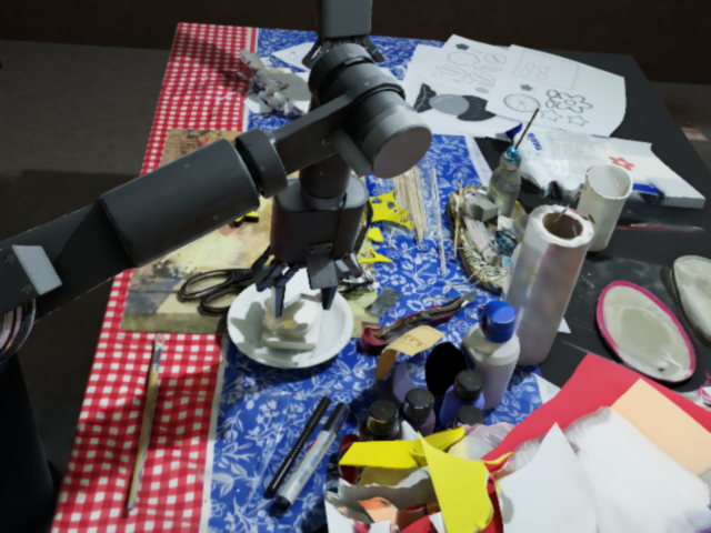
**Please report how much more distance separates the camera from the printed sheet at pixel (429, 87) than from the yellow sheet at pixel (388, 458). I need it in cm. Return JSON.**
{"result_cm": 72.3}

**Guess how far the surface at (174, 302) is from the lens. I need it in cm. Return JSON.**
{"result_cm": 100.0}

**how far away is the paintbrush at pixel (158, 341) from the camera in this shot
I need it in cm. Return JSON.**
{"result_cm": 94.0}

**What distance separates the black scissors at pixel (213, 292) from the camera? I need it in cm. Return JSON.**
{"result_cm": 100.5}

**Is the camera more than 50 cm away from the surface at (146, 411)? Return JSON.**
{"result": true}

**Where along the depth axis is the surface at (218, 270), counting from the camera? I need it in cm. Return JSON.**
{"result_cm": 103.6}

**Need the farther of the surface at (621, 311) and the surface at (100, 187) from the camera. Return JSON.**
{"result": "surface at (100, 187)"}

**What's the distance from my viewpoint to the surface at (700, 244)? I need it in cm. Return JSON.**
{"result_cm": 120.8}

